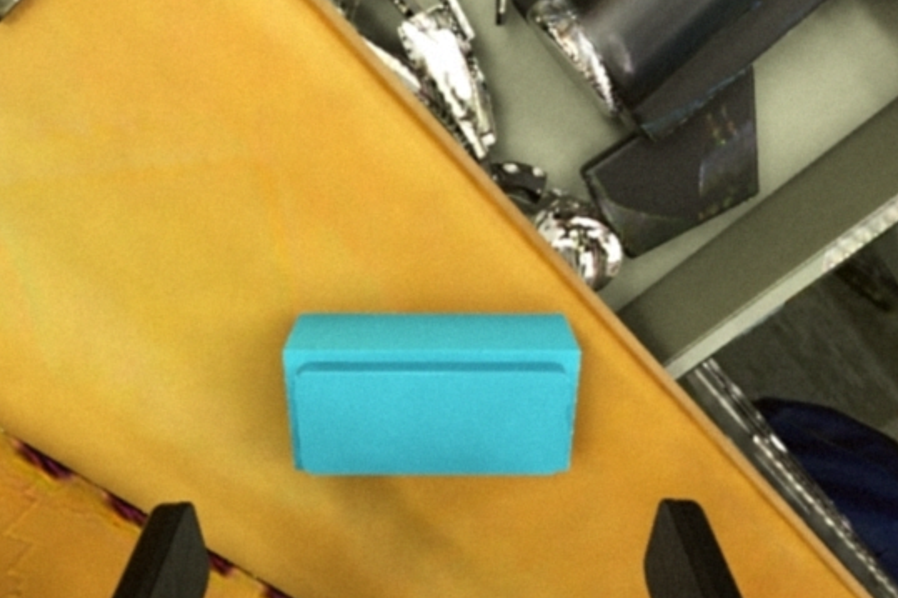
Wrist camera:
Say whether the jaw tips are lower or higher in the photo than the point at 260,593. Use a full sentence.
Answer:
The jaw tips are higher in the photo.
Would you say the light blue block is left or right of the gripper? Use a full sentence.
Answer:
With the gripper as reference, the light blue block sits to the left.
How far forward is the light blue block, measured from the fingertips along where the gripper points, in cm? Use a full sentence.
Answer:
The gripper's remaining advance to be level with the light blue block is 1.5 cm.
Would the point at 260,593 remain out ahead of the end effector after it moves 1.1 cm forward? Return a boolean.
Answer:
true
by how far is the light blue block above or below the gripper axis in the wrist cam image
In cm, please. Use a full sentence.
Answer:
In the end effector frame, the vertical misalignment between the approach axis and the light blue block is 0.8 cm up.
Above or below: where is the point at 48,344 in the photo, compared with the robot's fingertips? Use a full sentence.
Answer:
In the photo, the point at 48,344 is above the robot's fingertips.
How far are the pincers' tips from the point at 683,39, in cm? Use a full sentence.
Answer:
The distance from the fingertips to the point at 683,39 is 18.6 cm.
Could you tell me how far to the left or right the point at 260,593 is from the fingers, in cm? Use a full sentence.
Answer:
The left/right displacement of the point at 260,593 relative to the tool tip is 4.8 cm to the left.
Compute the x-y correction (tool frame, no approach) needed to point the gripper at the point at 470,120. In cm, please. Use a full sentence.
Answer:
Relative to where the gripper currently aims, the point at 470,120 lies 1.8 cm to the right and 1.8 cm up.
